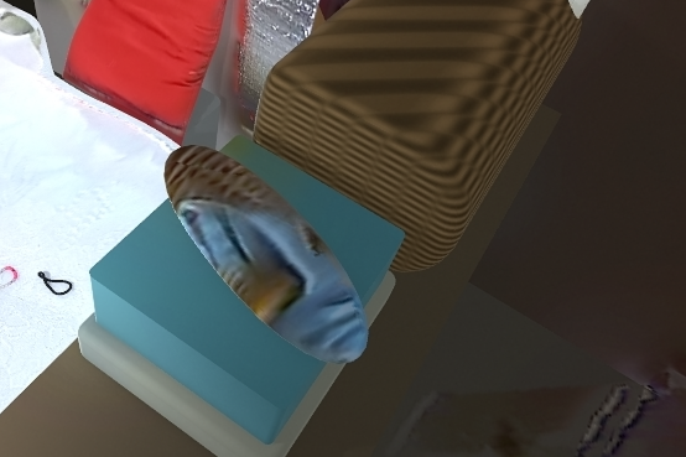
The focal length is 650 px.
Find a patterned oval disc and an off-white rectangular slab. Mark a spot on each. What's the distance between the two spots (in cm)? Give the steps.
Patterned oval disc: pixel (218, 212), depth ≈ 86.6 cm
Off-white rectangular slab: pixel (156, 387), depth ≈ 88.1 cm
Difference across the image ≈ 25.1 cm
Depth difference = 88.1 − 86.6 = 1.5 cm
Straight-line distance = √(difference across the image² + depth difference²) = √(25.1² + 1.5²) = 25.1 cm
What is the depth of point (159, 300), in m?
0.823
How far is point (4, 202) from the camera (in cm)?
139.7
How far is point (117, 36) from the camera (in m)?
1.673
